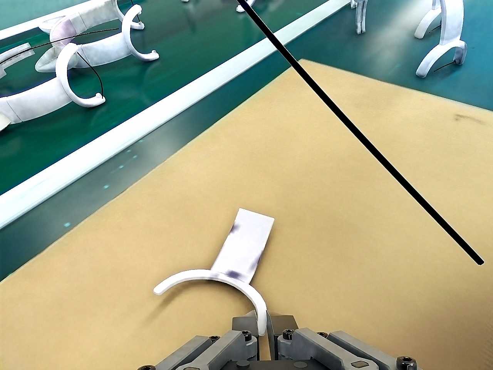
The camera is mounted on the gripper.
> Can you tell which is nearer the fingertips, the cat ear headband at 27,105 or the headband at 96,54? Format: JSON
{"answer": "cat ear headband"}
